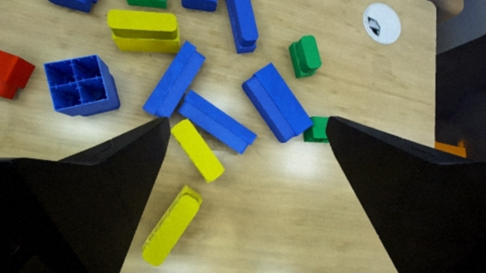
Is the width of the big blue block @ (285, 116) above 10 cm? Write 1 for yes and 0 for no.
0
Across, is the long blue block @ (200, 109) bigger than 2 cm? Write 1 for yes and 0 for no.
1
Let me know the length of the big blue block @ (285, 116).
12.6 cm
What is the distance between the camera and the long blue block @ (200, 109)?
31.1 cm
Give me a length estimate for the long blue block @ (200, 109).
12.4 cm
